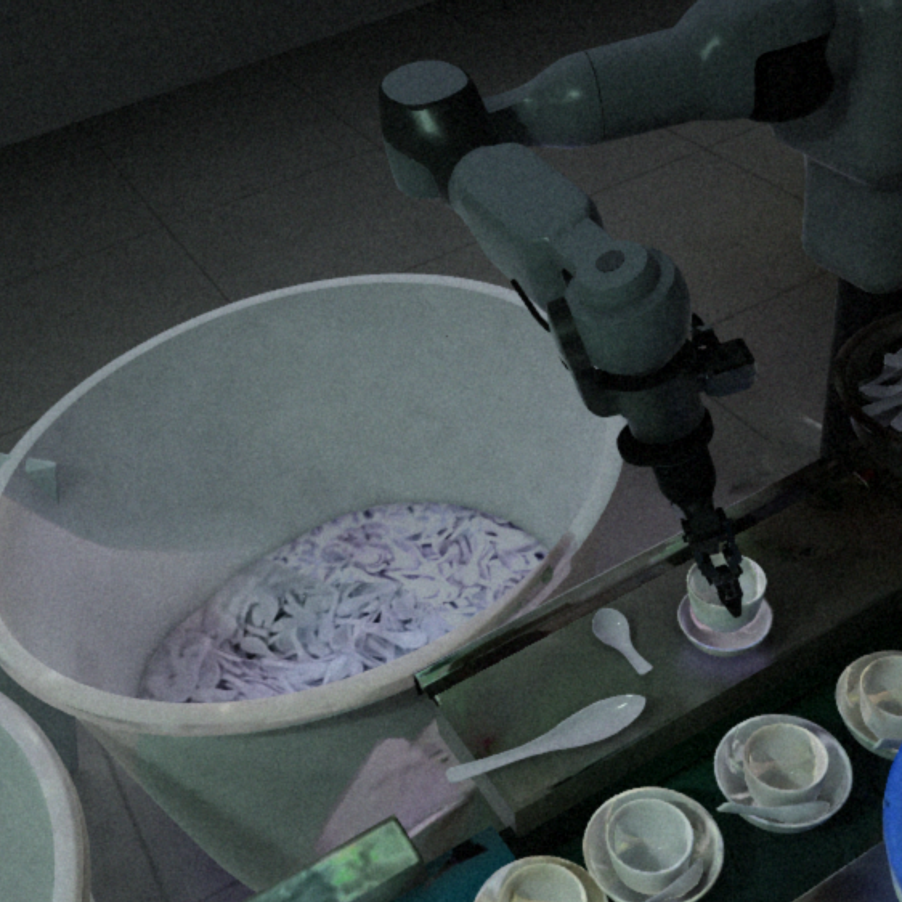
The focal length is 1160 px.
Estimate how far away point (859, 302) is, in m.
1.415
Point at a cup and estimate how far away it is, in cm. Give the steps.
Pixel: (644, 867)
Edges: (616, 811), (680, 875)
Size in the image = sqrt((680 - 616)^2 + (875 - 811)^2) = 91 px
Real size: about 7.2 cm
Distance = focal length * real size / size in the image = 1160 * 7.2 / 91 = 91.8 cm
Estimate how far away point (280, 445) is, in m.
2.156
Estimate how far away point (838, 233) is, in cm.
133.0
